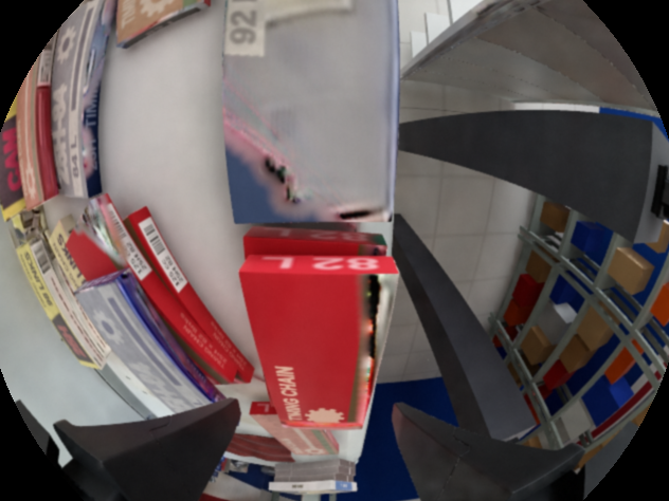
Input: Please report the distance between the lens and the timing chain box near 74,175. Tell me briefly.
Output: Somewhere near 8.1 centimetres.
Input: Say which is more distant from the camera: pixel 80,251 or pixel 576,325. Answer in a sentence.
Output: Pixel 576,325 is more distant.
Input: the red chain box near 342,310 further than 20 centimetres from cam
Output: Nope
Input: How far does the camera sit from pixel 209,335? Answer in a sentence.
Output: Pixel 209,335 sits about 12.8 centimetres away.
Input: How much further from the camera does pixel 418,39 appear to be than pixel 191,290? Tell me briefly.
Output: Roughly 89.0 centimetres.
Input: How far away does pixel 584,195 sit from the point where this was shot? Tell me briefly.
Output: About 19.4 centimetres.
